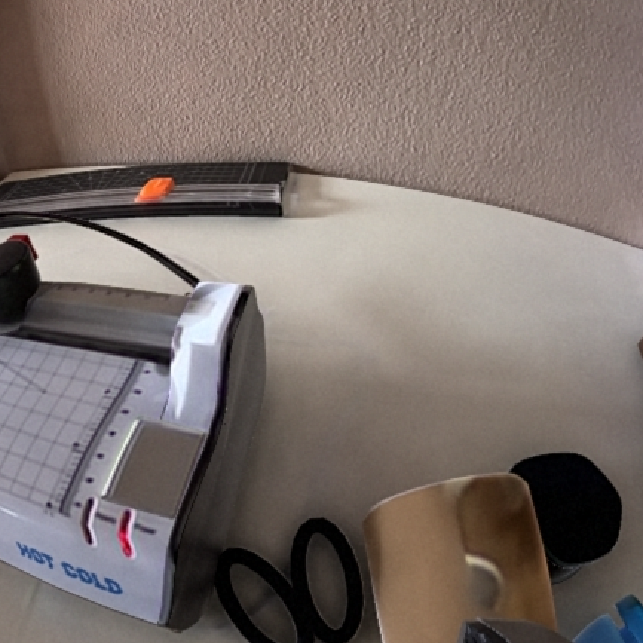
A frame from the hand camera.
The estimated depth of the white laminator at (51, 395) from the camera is 15.5 cm.
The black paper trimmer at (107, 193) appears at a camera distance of 36.4 cm.
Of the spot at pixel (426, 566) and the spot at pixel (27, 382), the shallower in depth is the spot at pixel (426, 566).
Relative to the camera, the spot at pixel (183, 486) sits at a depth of 13.1 cm.
